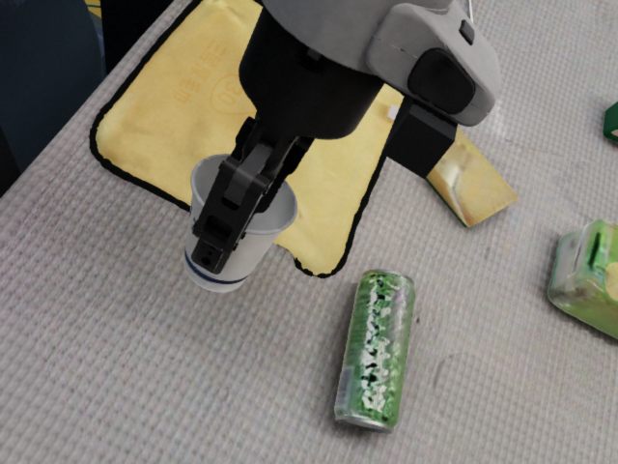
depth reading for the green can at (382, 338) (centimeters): 47.9
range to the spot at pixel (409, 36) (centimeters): 23.7
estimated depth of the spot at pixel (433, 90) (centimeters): 25.3
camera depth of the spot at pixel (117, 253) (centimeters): 49.8
